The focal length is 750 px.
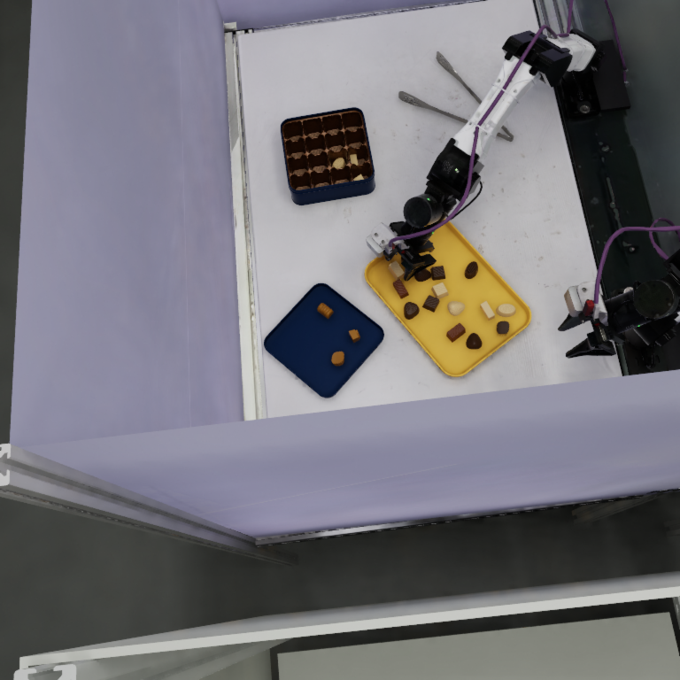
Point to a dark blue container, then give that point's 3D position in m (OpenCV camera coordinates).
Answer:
[306,328], at (-0.068, -0.023, 1.543)

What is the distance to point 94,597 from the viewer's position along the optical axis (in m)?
2.142

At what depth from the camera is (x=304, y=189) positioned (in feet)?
5.400

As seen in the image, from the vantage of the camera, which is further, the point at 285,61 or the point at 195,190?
the point at 285,61

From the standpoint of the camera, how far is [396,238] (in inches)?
51.72

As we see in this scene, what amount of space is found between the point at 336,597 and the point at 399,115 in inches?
51.04

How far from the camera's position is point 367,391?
1.494 meters

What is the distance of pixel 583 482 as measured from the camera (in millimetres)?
1138

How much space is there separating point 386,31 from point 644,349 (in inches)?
37.06

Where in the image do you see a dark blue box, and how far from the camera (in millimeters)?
(313, 198), 1619 millimeters

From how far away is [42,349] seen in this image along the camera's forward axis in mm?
625

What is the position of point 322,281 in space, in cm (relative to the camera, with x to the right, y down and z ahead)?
(-3.6, -12.4, 157.7)

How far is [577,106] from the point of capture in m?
1.647

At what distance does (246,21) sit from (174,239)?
0.957 meters

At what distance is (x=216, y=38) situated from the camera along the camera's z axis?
66.75 inches

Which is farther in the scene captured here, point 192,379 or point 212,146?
point 212,146

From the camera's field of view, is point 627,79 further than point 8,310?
No

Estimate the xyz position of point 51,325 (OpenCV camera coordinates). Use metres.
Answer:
(-0.249, -0.013, 0.650)

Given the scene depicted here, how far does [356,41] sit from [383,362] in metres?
0.793
